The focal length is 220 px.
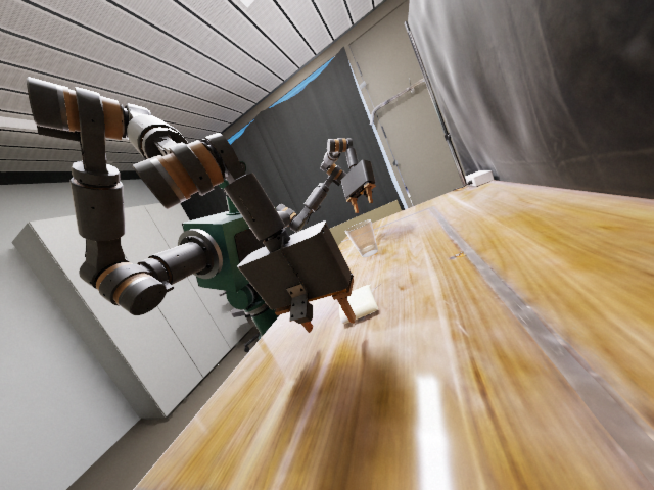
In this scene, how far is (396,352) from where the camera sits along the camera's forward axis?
0.292 m

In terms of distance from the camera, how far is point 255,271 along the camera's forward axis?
0.317 metres

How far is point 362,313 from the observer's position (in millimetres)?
399

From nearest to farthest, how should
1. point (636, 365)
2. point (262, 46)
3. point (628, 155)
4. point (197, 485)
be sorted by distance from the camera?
1. point (636, 365)
2. point (197, 485)
3. point (628, 155)
4. point (262, 46)

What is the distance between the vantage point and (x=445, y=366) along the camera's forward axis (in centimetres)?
24.2

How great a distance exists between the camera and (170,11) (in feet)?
4.110

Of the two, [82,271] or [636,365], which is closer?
[636,365]

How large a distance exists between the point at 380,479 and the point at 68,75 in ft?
7.503

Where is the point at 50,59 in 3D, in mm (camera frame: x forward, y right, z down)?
(1212, -1498, -1005)

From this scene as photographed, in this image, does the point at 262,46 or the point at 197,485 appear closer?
the point at 197,485

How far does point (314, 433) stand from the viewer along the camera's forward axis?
9.37 inches

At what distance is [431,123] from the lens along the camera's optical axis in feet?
6.859

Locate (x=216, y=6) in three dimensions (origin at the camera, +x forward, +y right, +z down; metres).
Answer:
(1.337, -0.663, -1.426)

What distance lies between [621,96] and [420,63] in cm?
114.0

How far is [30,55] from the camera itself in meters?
1.154

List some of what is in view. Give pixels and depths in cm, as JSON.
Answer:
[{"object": "white box", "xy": [480, 177], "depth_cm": 97.0}, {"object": "translucent cup", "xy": [365, 242], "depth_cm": 71.7}]

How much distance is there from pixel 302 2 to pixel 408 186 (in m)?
1.668

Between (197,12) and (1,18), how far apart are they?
0.839 meters
